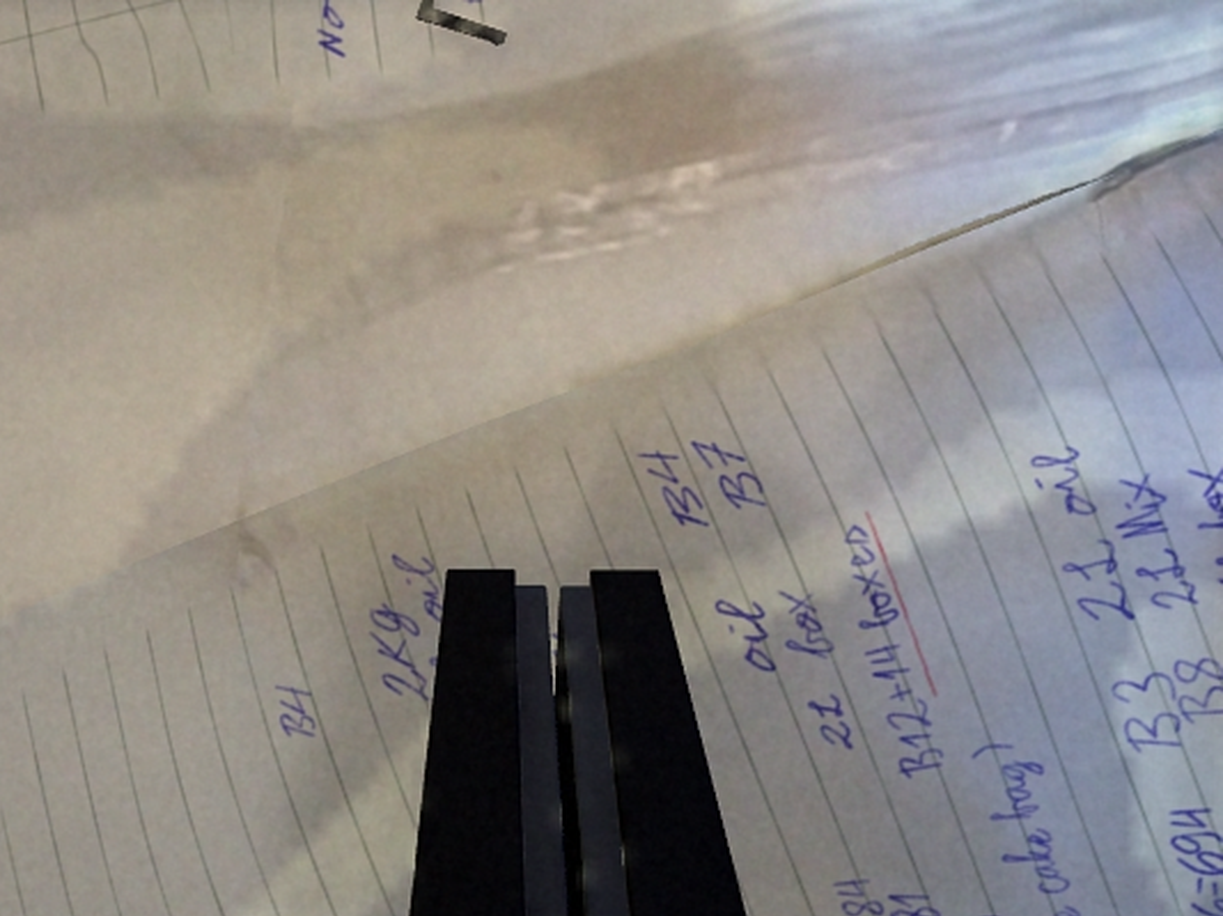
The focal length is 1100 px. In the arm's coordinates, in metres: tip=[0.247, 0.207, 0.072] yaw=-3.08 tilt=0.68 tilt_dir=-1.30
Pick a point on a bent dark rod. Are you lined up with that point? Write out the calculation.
Bent dark rod: at (427, 14)
Where the gripper would land if lowered vertically: (572, 650)
Gap right in the picture ≈ -0.018 m
Gap up in the picture ≈ 0.082 m
Picture right, in the arm's axes = (cos(yaw), sin(yaw)) = (cos(-3.08), sin(-3.08)) = (-0.998, -0.062)
Picture up, in the arm's axes = (-sin(yaw), cos(yaw)) = (0.062, -0.998)
Move = gap right · picture right + gap up · picture up = -0.018 · (-0.998, -0.062) + 0.082 · (0.062, -0.998) = (0.023, -0.081) m
Goal = tip + move = (0.247, 0.207) + (0.023, -0.081) = (0.270, 0.126) m
Length of the move = √(0.023² + (-0.081)²) = 0.084 m
Lined up (within 0.02 m)? 0.084 ≥ 0.02, so no
